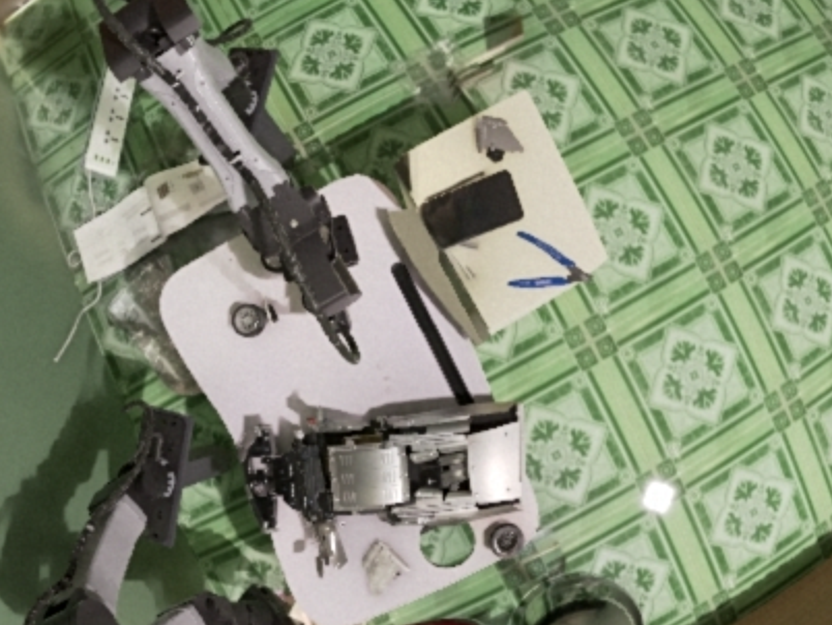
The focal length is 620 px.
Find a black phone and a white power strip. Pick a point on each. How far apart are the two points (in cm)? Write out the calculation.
Black phone: pixel (481, 203), depth ~ 87.9 cm
White power strip: pixel (119, 100), depth ~ 123.0 cm
Offset in the image plane ~ 78.3 cm
Depth offset = 123.0 - 87.9 = 35.1 cm
Distance = sqrt(offset in the image plane**2 + depth offset**2) = sqrt(78.3**2 + 35.1**2) = 85.8 cm
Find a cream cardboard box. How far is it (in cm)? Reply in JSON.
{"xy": [437, 160], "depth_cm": 90.1}
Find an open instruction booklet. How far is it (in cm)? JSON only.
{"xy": [114, 234], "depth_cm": 122.3}
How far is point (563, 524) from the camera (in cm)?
105.4
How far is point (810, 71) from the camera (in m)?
1.019
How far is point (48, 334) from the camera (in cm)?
106.5
